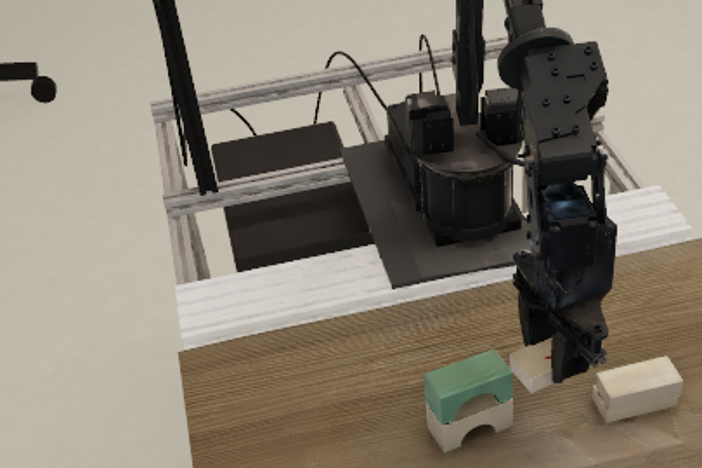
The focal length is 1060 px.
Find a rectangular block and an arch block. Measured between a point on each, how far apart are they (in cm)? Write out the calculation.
Rectangular block: pixel (619, 387), depth ≈ 81.7 cm
Arch block: pixel (448, 434), depth ≈ 81.0 cm
Gap in the image plane ≈ 13.8 cm
Depth gap = 81.7 - 81.0 = 0.7 cm
Total distance = sqrt(gap in the image plane^2 + depth gap^2) = sqrt(13.8^2 + 0.7^2) = 13.8 cm
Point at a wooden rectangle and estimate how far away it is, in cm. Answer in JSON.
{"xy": [539, 375], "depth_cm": 73.1}
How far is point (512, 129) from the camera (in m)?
0.972
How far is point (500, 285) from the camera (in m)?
0.967
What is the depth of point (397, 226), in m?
1.056
